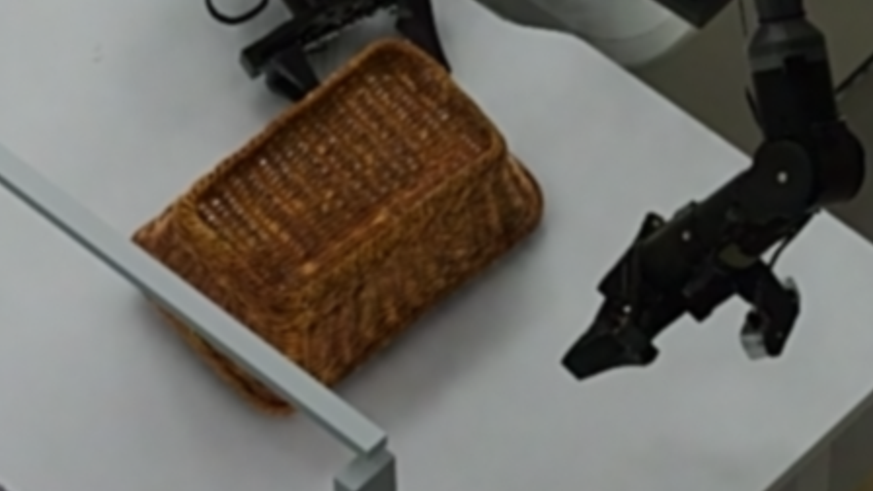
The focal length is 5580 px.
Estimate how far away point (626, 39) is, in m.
4.55
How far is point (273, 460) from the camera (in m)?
4.06
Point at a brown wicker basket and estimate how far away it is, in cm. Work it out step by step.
Location: (349, 320)
Edges: (268, 124), (419, 319)
Span in pixels = sqrt((419 - 268)^2 + (319 - 124)^2) = 247 px
Physical span: about 18.4 cm
Depth = focal length * physical span / span in pixels = 5580 * 18.4 / 247 = 415.7 cm
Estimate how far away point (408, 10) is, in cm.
427.6
